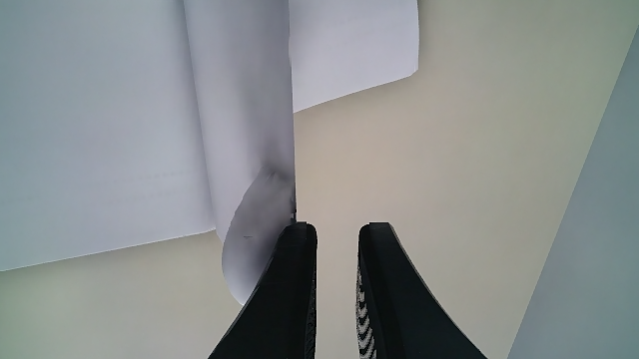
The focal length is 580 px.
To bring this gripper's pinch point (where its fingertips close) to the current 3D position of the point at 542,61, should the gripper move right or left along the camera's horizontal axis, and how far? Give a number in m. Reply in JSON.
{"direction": "right", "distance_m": 0.077}

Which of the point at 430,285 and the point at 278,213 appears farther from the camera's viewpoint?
the point at 430,285

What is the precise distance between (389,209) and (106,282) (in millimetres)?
105

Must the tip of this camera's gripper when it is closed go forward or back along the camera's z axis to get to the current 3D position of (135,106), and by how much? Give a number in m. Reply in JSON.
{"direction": "forward", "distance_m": 0.032}

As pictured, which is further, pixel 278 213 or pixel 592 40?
pixel 592 40

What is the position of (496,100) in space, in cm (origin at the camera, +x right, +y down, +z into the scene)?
(6.5, -2.9, 21.3)

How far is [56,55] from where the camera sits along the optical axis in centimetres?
14.3

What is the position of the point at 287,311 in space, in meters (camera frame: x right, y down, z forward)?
(-0.005, 0.021, 0.091)

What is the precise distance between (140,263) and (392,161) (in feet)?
0.310

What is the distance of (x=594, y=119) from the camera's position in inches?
9.31

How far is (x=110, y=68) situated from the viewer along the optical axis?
149 millimetres

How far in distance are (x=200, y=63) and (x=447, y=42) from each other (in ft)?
0.286

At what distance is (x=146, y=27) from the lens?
0.146 m

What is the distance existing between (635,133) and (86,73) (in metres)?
0.198

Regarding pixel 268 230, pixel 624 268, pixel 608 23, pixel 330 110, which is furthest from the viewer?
pixel 624 268

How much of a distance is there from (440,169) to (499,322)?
112 millimetres

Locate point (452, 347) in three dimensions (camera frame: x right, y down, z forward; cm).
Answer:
(1.9, 2.4, 8.2)

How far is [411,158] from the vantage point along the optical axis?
0.213 m

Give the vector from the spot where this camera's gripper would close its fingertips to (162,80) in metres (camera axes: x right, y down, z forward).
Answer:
(-0.045, -0.044, 0.030)

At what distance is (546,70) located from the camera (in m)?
0.214

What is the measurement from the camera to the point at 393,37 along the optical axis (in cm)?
17.7

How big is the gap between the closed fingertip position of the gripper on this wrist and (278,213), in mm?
20

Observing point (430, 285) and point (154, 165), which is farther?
point (430, 285)

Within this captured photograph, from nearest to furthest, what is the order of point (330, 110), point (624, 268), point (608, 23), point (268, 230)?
point (268, 230) < point (330, 110) < point (608, 23) < point (624, 268)

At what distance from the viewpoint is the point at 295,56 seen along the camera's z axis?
6.71 inches

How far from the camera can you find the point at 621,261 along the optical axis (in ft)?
0.779

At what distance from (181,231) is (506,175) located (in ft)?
0.431
